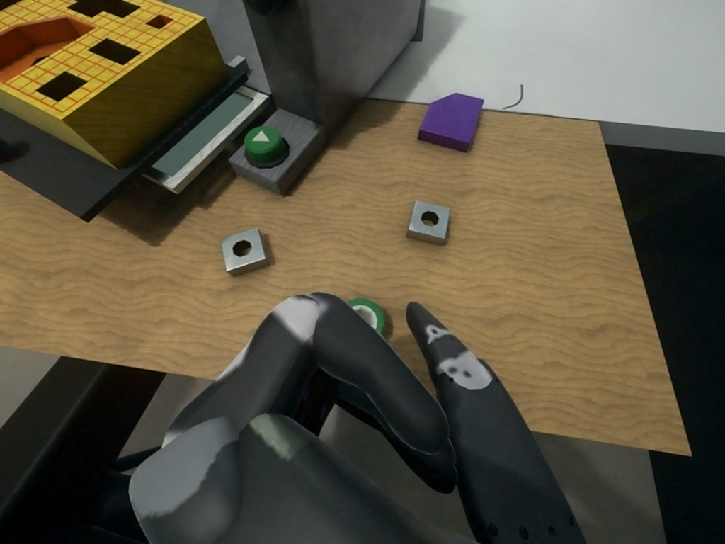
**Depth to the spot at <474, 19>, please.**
0.325 meters

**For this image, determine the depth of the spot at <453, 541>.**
0.044 meters

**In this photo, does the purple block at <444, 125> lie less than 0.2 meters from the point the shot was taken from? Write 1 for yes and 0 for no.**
0

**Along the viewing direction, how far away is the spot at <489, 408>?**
0.099 meters

